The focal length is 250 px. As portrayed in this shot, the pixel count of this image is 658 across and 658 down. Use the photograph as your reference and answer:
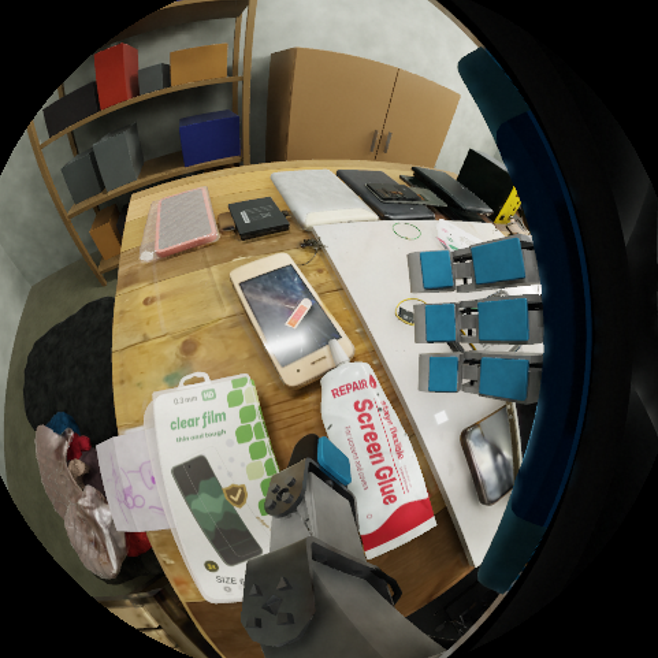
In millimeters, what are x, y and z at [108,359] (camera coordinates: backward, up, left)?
(-701, -125, 879)

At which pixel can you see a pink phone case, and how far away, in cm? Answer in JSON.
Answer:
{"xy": [196, 225], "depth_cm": 26.7}

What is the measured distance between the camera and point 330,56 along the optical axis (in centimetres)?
60.1

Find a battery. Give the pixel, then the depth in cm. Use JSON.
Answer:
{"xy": [264, 209], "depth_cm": 30.0}

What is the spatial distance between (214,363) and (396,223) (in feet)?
0.976

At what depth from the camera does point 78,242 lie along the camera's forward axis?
744 mm

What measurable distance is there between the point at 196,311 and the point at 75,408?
97.8cm

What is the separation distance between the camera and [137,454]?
135mm

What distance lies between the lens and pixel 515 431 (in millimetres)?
162

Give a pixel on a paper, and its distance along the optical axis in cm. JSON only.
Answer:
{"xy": [123, 474], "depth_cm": 12.3}

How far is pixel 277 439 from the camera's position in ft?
0.554

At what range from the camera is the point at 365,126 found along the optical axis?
99.8 centimetres

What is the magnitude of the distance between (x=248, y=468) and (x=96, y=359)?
1.046 metres

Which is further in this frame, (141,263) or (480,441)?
(141,263)

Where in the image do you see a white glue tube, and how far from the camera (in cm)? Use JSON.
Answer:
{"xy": [380, 506], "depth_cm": 14.0}

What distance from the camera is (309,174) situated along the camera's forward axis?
0.386m

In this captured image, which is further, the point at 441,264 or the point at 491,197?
the point at 491,197

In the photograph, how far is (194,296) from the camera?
22.4cm

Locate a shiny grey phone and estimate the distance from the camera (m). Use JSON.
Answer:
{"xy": [495, 457], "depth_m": 0.157}

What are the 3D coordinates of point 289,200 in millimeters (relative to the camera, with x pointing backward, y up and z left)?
(-326, 190, 58)

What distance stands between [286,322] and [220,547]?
187mm

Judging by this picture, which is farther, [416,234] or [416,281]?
[416,234]
